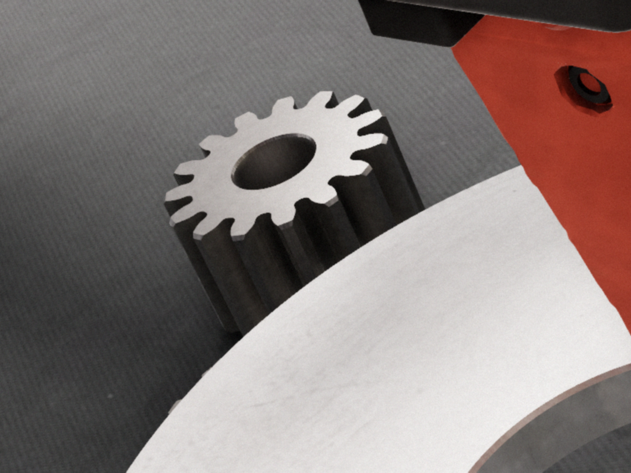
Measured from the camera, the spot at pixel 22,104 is 456 mm away.
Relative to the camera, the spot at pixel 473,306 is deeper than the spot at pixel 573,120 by 52 mm.
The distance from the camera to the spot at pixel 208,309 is 360 mm.
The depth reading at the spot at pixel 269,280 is 333 mm.
